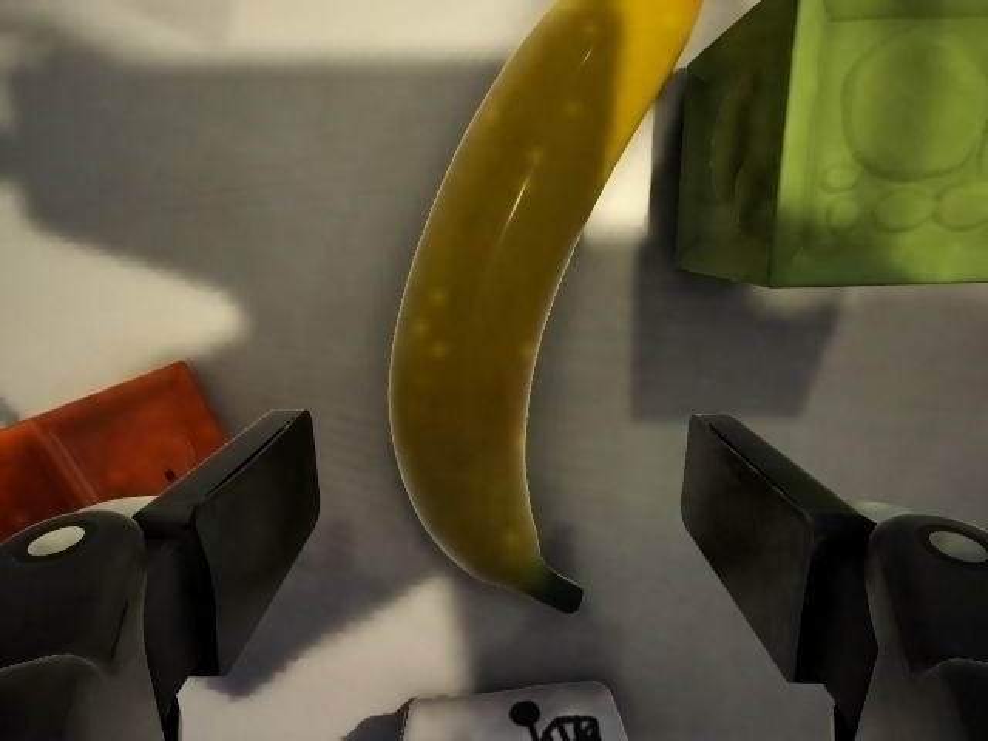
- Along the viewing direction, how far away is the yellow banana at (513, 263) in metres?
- 0.112 metres
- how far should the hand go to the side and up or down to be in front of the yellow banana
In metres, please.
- Right by 0.003 metres; up by 0.033 metres
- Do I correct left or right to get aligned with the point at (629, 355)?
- Right
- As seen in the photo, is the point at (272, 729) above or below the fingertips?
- Below
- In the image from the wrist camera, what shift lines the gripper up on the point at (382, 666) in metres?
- Left by 0.042 metres; down by 0.114 metres
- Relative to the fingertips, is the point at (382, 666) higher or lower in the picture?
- Lower
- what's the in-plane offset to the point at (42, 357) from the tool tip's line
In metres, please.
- Left by 0.140 metres; up by 0.002 metres
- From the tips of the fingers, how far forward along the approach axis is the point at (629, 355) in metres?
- 0.061 metres
